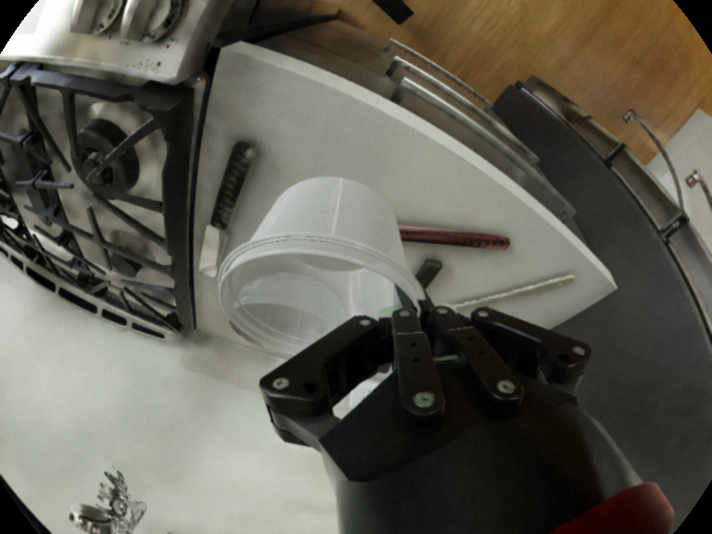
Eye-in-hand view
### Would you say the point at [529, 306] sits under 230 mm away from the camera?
no

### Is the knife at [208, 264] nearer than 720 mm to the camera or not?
yes

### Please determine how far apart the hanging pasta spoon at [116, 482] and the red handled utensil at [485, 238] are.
~567 mm

